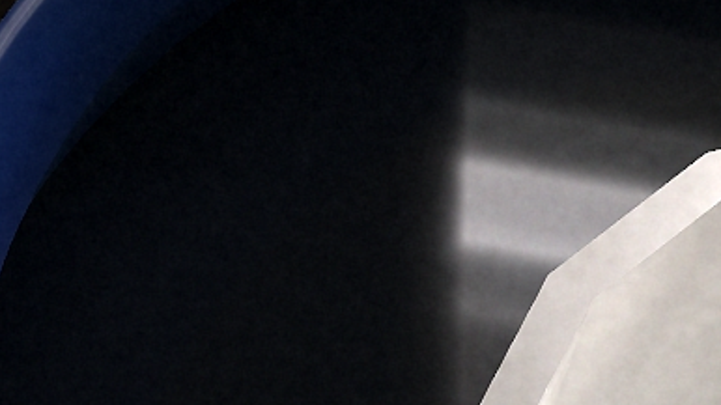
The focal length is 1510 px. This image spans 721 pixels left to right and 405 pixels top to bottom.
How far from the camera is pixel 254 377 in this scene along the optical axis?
0.466m

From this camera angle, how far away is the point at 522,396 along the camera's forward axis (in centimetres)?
8.7

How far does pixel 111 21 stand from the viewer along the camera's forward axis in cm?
44.1

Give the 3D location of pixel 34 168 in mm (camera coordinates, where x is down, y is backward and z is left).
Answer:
(-9, -423, 90)

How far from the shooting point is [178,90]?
53.1 cm

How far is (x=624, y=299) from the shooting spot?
0.098 meters

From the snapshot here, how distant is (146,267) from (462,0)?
15.4 cm

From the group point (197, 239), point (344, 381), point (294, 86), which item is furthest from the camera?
point (294, 86)

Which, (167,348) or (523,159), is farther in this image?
(523,159)

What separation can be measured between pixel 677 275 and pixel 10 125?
325 mm

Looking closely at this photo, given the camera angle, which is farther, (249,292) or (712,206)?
(249,292)

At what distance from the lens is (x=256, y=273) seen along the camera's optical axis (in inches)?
19.16

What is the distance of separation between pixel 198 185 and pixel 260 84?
4.7 centimetres

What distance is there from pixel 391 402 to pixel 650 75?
6.10 inches

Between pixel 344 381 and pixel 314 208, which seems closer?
pixel 344 381

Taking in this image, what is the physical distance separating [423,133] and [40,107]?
0.145 meters

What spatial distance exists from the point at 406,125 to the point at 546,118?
0.048m

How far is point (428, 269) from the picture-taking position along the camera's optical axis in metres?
0.484

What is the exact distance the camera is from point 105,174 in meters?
0.512

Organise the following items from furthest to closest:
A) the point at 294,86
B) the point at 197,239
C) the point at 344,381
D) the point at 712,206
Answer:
1. the point at 294,86
2. the point at 197,239
3. the point at 344,381
4. the point at 712,206

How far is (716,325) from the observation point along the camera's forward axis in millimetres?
136

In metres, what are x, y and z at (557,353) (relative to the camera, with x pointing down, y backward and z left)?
(0.009, -0.087, -0.011)

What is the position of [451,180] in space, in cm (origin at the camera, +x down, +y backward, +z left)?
(-0.7, -50.4, -3.0)
